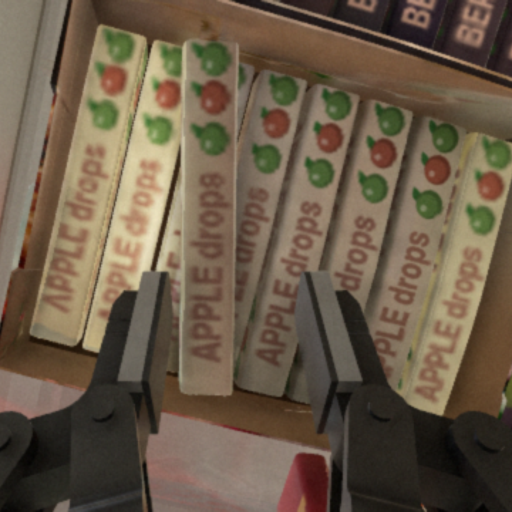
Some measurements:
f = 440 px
The spot at <475, 303>: still ahead of the fingertips after they advance 3 cm in the direction they face? (Y/N)
Answer:
N
How far forward of the tool tip is the white candy box at <212, 155>, along the tool axis? (Unit: centimetres) A rough figure will do. Number only.
Answer:
3
Is the spot at <353, 125> beyond where the jaws end up after a 4 cm advance along their pointing direction? (Y/N)
Answer:
Y
Along the approach direction, how far must the gripper still advance to reach the spot at <86, 93>? (Unit: centimetres) A rough figure will do. Number only.
Answer:
6
Is the gripper to the left of the spot at <353, 125> in the image? (Y/N)
Answer:
Y
How far to the side of the end effector does the spot at <475, 303> lie? (Unit: centimetres) A rough figure will do.
Answer:
8 right
